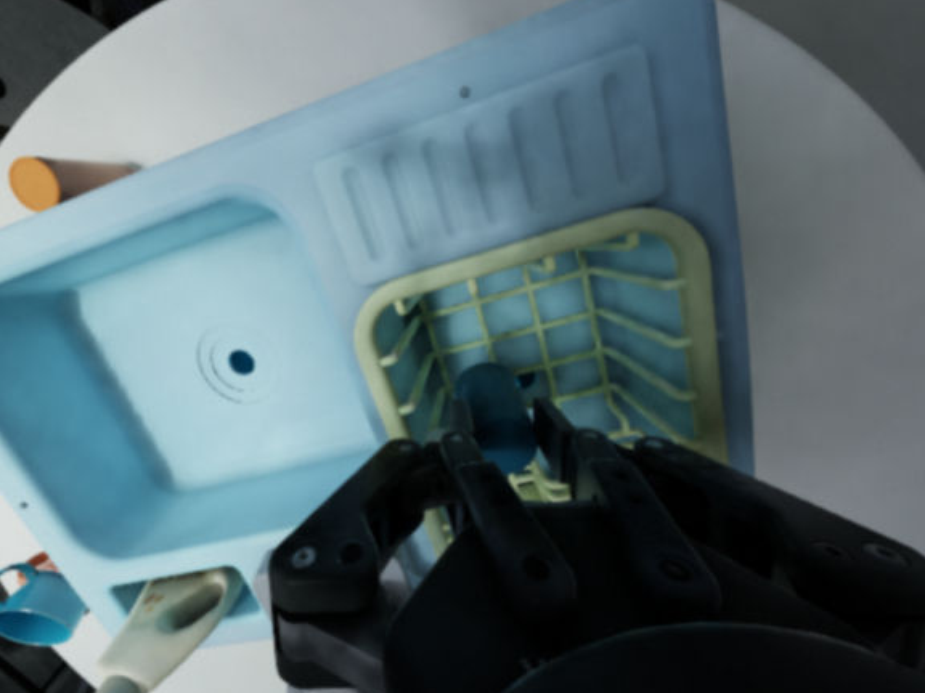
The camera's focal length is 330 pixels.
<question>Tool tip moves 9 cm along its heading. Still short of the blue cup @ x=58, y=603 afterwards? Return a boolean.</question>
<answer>False</answer>
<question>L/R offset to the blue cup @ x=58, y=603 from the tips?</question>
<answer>Left 33.0 cm.</answer>
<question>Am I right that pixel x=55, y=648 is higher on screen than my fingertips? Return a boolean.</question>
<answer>False.</answer>
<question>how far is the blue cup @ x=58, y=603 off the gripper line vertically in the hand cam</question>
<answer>Down 19.3 cm.</answer>
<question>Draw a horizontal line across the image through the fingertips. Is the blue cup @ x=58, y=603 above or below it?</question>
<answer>Below.</answer>
